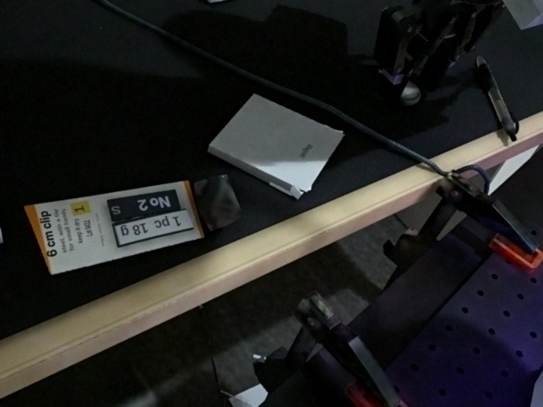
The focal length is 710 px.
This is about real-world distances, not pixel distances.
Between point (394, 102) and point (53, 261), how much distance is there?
348 millimetres

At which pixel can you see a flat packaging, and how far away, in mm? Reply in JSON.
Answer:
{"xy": [159, 224], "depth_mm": 511}

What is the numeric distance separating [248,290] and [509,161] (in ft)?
1.871

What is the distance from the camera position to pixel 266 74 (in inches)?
26.27

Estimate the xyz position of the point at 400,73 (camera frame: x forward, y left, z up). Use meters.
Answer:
(0.633, -0.115, 0.116)

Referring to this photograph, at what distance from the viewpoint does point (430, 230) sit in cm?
66.1

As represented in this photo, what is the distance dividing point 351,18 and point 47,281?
45.4 centimetres

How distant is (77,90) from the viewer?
595mm

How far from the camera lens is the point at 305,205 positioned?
568 mm

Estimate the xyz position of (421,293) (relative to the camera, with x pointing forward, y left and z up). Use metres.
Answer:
(0.578, -0.122, -0.074)

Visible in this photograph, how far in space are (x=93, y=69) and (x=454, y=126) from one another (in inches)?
13.43

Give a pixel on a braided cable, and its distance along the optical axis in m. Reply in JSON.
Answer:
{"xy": [211, 57], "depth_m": 0.659}

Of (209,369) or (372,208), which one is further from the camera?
(209,369)

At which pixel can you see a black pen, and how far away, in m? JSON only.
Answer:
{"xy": [492, 92], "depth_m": 0.718}

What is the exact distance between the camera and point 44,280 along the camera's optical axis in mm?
469

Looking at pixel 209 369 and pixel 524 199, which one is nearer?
pixel 524 199

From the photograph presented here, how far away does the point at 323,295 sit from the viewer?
1.460m

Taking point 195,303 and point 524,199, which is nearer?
point 195,303

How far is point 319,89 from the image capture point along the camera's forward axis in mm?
671

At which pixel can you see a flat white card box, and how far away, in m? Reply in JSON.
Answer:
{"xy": [295, 167], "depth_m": 0.578}

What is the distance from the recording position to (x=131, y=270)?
490 millimetres
